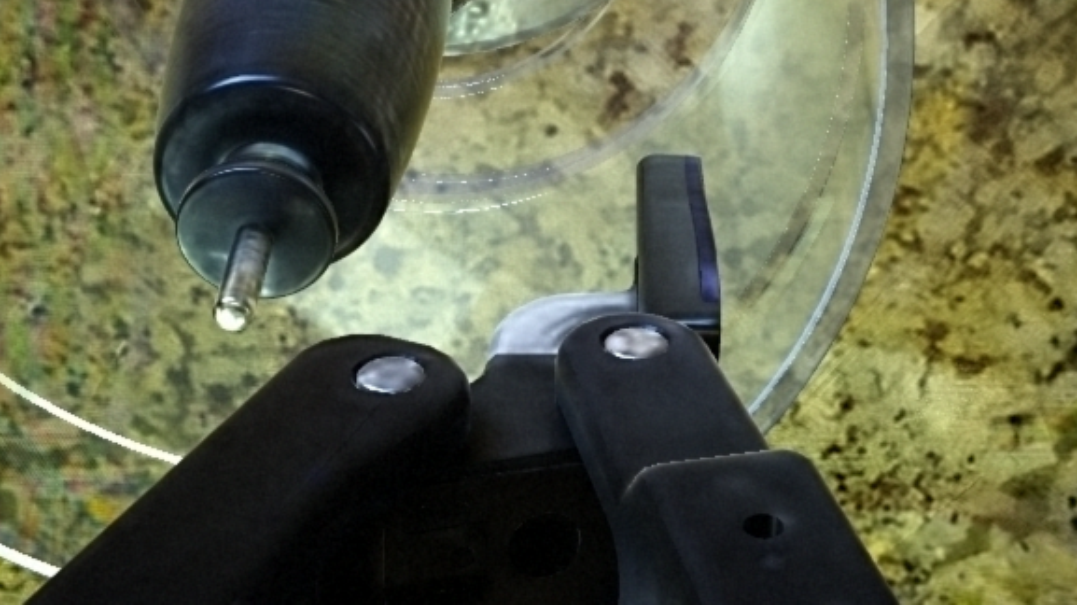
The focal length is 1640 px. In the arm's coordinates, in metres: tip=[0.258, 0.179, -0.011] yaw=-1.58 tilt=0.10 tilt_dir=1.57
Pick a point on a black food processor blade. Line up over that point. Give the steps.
Black food processor blade: pixel (258, 144)
Going straight down, the gripper lands at: (885, 56)
Offset right in the picture ≈ -0.085 m
Offset up in the picture ≈ -0.016 m
Picture right, in the arm's axes = (cos(yaw), sin(yaw)) = (cos(-1.58), sin(-1.58)) = (-0.009, -1.000)
Picture up, in the arm's axes = (-sin(yaw), cos(yaw)) = (1.000, -0.009)
Move = offset right · picture right + offset up · picture up = -0.085 · (-0.009, -1.000) + (-0.016) · (1.000, -0.009) = (-0.015, 0.085) m
Goal = tip + move = (0.258, 0.179) + (-0.015, 0.085) = (0.243, 0.264) m
Distance to move = √((-0.015)² + 0.085²) = 0.086 m
Lined up before moving (within 0.02 m)? 0.086 ≥ 0.02, so no
